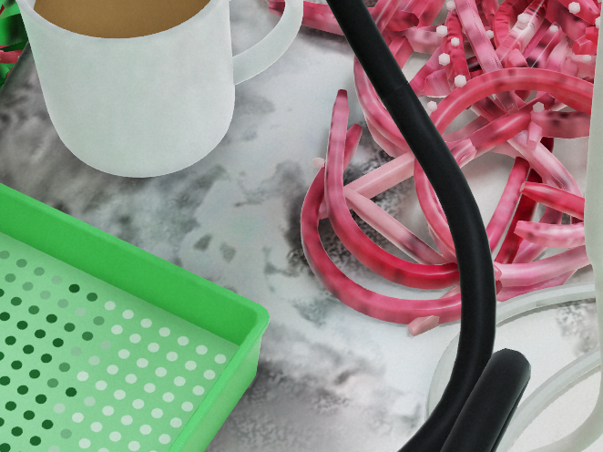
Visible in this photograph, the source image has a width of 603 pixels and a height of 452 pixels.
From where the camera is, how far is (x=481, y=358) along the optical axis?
1.105 feet

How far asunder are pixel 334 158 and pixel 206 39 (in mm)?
63

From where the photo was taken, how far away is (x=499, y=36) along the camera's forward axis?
0.724 m

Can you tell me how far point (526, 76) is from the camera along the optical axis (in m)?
0.685

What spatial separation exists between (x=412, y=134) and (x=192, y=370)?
1.035 ft

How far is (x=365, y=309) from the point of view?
68.1 centimetres

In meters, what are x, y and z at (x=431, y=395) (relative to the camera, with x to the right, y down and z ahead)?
(0.042, 0.055, 0.658)

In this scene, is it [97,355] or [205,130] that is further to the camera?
[205,130]

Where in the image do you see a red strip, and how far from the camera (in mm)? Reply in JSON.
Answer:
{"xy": [344, 228], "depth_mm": 691}

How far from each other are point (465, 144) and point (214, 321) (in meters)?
0.108

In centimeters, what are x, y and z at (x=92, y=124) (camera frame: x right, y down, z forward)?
(-7.2, -3.5, 69.8)

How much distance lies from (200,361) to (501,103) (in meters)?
0.137

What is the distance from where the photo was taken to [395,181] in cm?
71.0

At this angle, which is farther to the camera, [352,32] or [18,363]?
[18,363]

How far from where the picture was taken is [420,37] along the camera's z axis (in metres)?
0.743

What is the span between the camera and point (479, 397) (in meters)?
0.267

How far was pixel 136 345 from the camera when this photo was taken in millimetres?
666

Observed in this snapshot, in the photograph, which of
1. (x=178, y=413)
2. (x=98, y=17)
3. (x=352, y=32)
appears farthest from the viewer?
(x=98, y=17)
